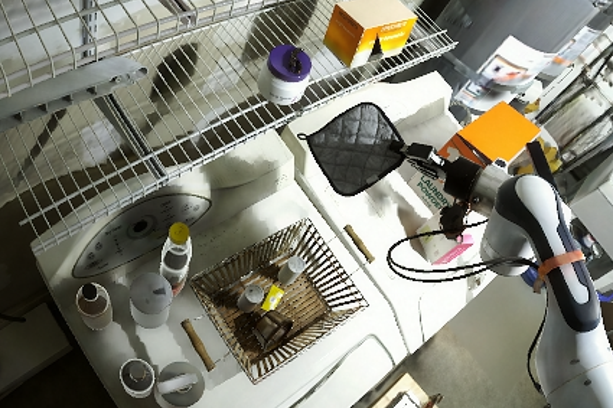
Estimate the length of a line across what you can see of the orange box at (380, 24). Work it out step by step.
Real size ≈ 22.9 cm
Opposite edges: (323, 42), (413, 14)
Apparent size = √((413 − 323)² + (42 − 14)²) = 94 px
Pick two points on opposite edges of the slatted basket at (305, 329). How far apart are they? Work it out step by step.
Real size ≈ 25.7 cm
Opposite edges: (253, 245), (308, 348)
Apparent size = √((308 − 253)² + (348 − 245)²) = 117 px
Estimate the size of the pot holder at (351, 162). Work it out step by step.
Real size ≈ 16.8 cm
Opposite edges: (320, 170), (391, 121)
Apparent size = √((391 − 320)² + (170 − 121)²) = 86 px
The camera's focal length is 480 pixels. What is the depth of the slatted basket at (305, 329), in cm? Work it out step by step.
Distance = focal length × real size ÷ apparent size = 480 × 25.7 ÷ 117 = 105.4 cm
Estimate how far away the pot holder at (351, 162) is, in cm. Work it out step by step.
Distance = focal length × real size ÷ apparent size = 480 × 16.8 ÷ 86 = 93.8 cm
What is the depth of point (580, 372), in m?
0.535
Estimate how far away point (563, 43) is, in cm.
158.2
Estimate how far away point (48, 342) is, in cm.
138.6
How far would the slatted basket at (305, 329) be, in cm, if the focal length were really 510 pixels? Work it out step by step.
Distance = focal length × real size ÷ apparent size = 510 × 25.7 ÷ 117 = 112.0 cm
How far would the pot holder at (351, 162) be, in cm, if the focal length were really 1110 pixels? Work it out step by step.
Distance = focal length × real size ÷ apparent size = 1110 × 16.8 ÷ 86 = 216.8 cm
